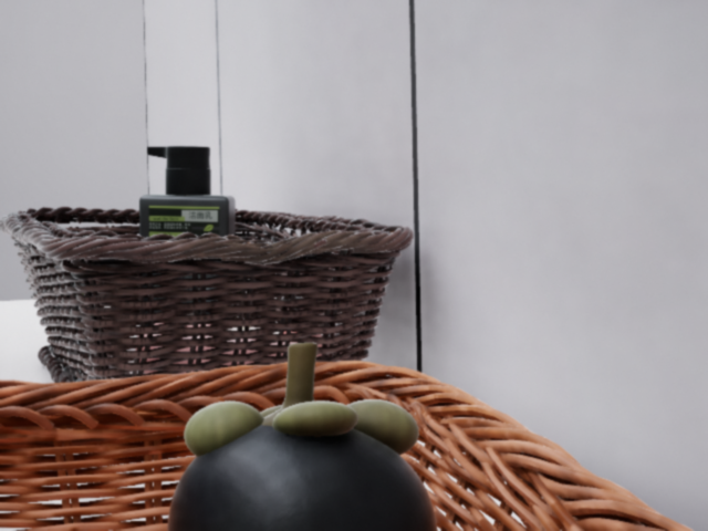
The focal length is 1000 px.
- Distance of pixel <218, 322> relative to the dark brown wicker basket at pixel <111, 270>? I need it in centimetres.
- About 6.1 cm
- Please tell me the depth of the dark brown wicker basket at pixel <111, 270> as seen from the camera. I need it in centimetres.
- About 46.6 cm
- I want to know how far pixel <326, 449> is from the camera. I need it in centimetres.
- About 21.8 cm
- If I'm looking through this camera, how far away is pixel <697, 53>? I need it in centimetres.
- About 36.9 cm
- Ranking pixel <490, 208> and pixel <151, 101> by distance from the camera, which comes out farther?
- Pixel <151, 101>
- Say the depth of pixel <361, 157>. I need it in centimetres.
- About 63.4 cm
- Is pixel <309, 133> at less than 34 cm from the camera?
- No
